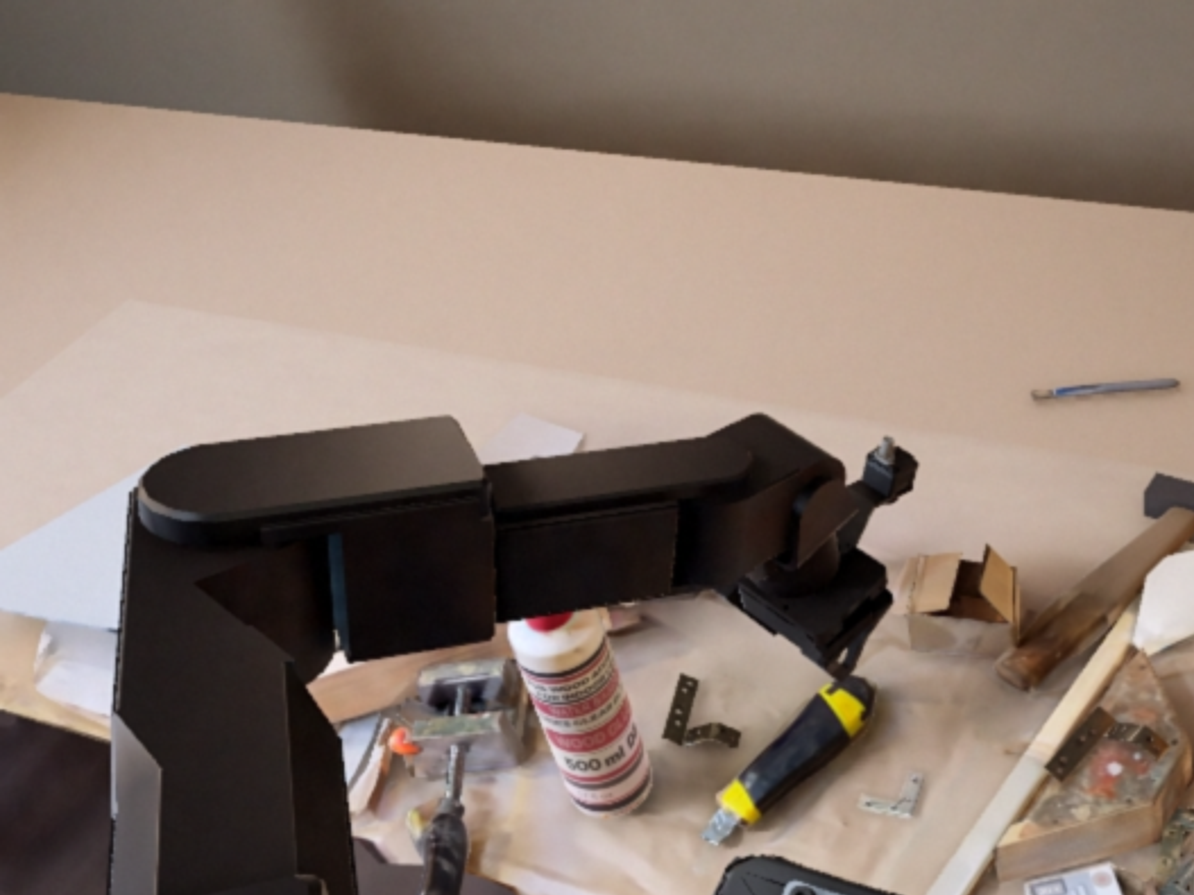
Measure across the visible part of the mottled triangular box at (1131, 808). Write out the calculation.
True size: about 7.0 cm
Edges: (1075, 768), (1164, 832)
Apparent size = sqrt((1164 - 1075)^2 + (832 - 768)^2) = 110 px
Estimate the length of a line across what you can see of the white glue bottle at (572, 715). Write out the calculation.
True size: about 6.1 cm
Edges: (541, 726), (627, 698)
Apparent size = sqrt((627 - 541)^2 + (726 - 698)^2) = 90 px
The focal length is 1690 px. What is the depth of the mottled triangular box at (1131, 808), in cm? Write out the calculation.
Distance = focal length * true size / apparent size = 1690 * 7.0 / 110 = 107.5 cm
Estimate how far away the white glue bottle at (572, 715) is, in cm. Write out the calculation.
Distance = focal length * true size / apparent size = 1690 * 6.1 / 90 = 114.5 cm
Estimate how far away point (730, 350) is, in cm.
157.9
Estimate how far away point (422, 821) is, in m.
1.182
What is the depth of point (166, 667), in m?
0.728
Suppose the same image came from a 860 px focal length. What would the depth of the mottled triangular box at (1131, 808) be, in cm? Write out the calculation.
Distance = focal length * true size / apparent size = 860 * 7.0 / 110 = 54.7 cm
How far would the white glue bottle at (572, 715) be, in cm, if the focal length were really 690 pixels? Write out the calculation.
Distance = focal length * true size / apparent size = 690 * 6.1 / 90 = 46.8 cm
